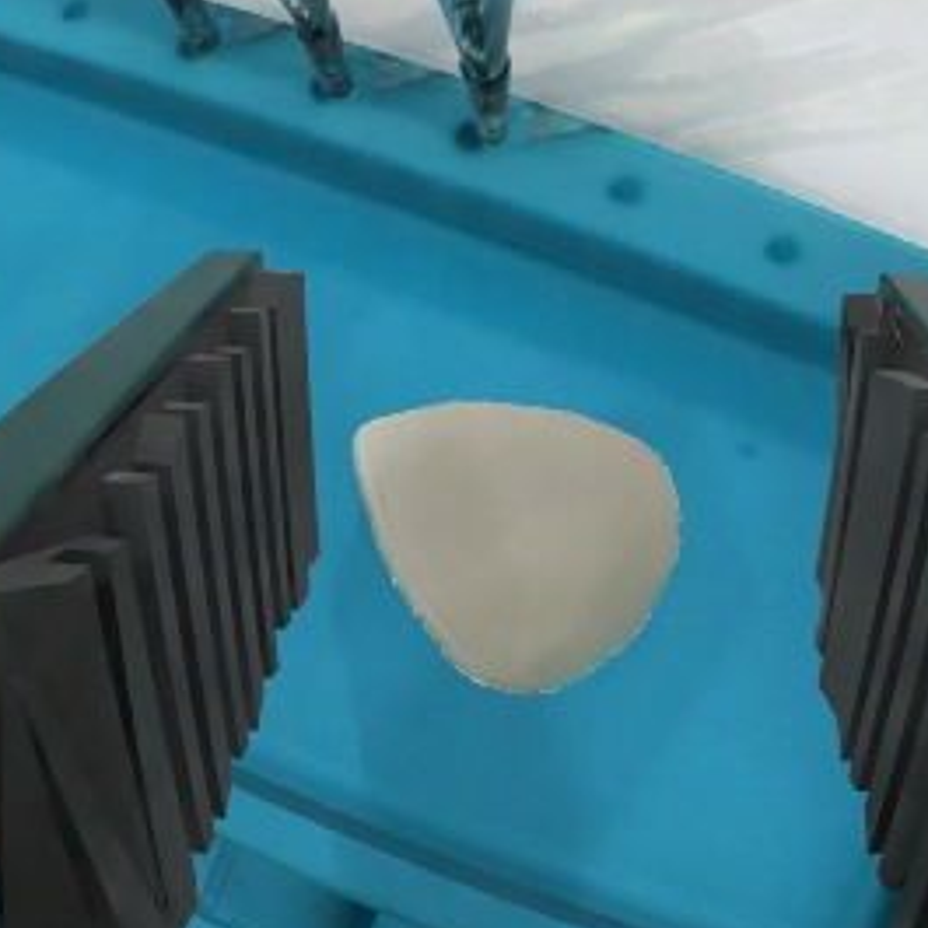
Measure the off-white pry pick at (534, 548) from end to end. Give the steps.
True span ≈ 2.7 cm
Endpoints: (378, 548), (678, 548)
Span in pixels = 678 − 378 = 300 px
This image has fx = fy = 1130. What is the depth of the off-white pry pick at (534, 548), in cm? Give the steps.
Distance = focal length × true span / span in pixels = 1130 × 2.7 / 300 = 10.2 cm
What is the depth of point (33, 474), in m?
0.05
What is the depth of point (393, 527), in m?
0.10
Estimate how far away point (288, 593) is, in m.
0.08
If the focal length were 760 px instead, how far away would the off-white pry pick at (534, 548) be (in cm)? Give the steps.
Distance = focal length × true span / span in pixels = 760 × 2.7 / 300 = 6.8 cm
